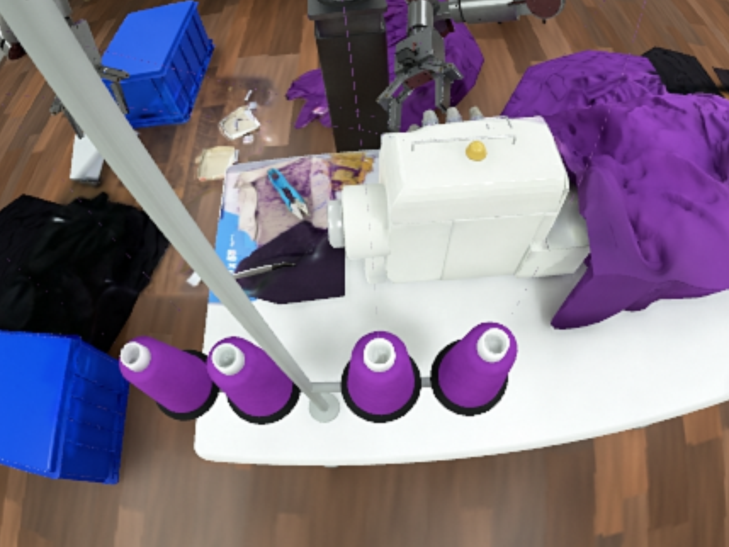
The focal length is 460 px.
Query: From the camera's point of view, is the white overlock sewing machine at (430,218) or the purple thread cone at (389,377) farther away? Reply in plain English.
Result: My answer is the white overlock sewing machine.
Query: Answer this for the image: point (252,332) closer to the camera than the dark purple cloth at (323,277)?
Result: yes
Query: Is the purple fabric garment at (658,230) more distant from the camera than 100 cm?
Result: no
